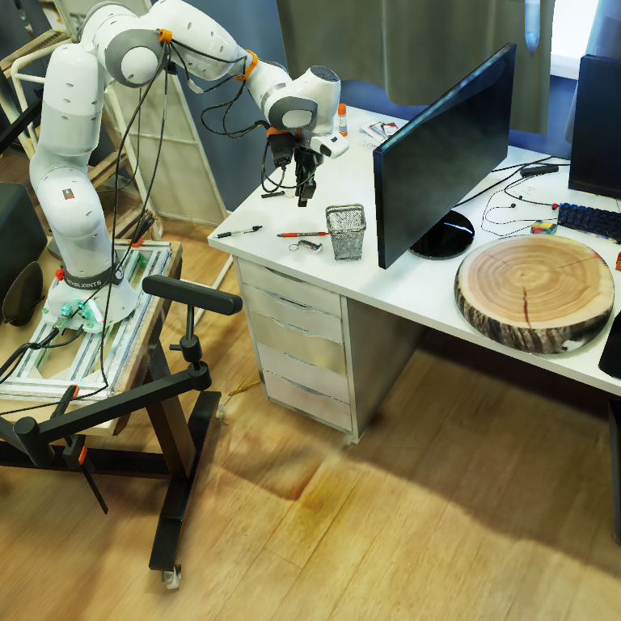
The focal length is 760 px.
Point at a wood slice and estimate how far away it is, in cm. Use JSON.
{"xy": [559, 315], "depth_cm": 169.6}
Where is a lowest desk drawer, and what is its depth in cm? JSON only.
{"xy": [281, 389], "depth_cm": 250.6}
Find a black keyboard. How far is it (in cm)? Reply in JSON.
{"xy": [576, 214], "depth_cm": 201.3}
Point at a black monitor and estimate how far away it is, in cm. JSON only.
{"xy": [476, 109], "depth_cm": 183.0}
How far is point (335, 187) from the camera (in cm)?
221.8
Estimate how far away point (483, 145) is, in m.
1.937
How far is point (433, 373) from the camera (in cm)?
264.6
